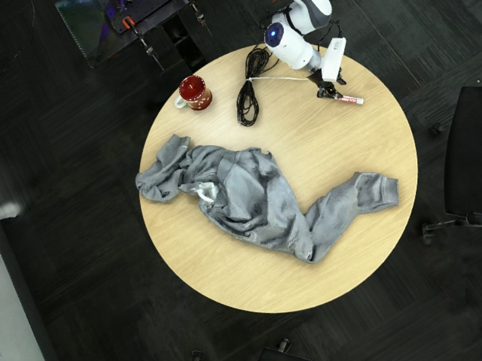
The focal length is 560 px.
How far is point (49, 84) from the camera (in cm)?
301.6
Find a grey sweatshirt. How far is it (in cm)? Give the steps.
Position in the image: (232, 180)
Edge pixels: (137, 174), (353, 220)
Span in pixels = √((353 − 137)² + (220 − 174)²) = 221 px
Physical span ≈ 71.9 cm
Distance = focal length × physical span / span in pixels = 560 × 71.9 / 221 = 182.2 cm
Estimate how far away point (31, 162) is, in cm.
291.7
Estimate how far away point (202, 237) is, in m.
1.808
